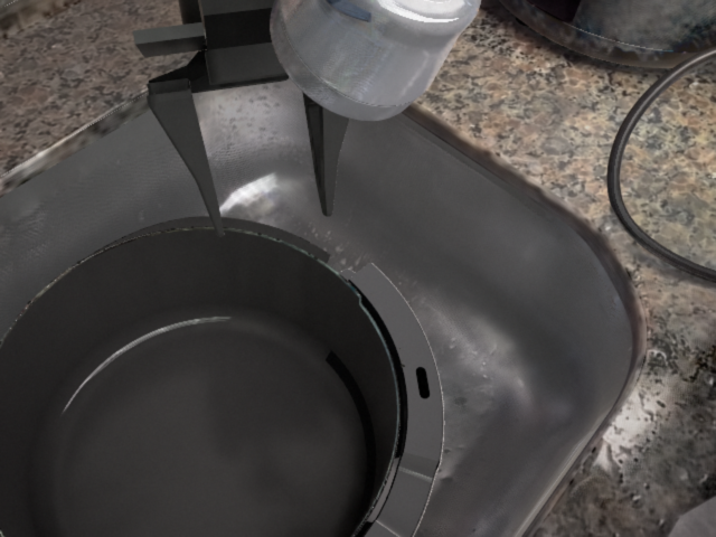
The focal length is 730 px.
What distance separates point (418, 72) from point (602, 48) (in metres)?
0.33

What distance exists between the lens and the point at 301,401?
1.679 feet

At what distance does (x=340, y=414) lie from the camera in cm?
50.9

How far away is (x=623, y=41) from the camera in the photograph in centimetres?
46.7

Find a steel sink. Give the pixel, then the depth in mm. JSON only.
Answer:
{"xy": [612, 264], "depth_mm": 419}

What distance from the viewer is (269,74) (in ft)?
1.12

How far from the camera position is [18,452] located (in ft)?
1.43

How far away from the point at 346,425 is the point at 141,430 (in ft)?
0.45

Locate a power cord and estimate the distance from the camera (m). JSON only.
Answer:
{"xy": [706, 275], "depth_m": 0.405}

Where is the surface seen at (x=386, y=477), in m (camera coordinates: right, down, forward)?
(0.015, 0.111, 0.387)

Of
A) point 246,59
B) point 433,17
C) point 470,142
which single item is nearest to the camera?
point 433,17

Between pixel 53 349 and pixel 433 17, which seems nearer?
pixel 433 17

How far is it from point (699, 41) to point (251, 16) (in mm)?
322

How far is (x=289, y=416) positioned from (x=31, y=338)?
173 mm

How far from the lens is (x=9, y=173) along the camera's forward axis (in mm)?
408

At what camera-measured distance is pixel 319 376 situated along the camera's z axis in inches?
20.61

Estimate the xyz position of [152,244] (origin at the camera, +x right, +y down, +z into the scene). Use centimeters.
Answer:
(-12.9, -1.5, 45.9)

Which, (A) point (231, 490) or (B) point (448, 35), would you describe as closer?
(B) point (448, 35)

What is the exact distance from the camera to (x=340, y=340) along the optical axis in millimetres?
499
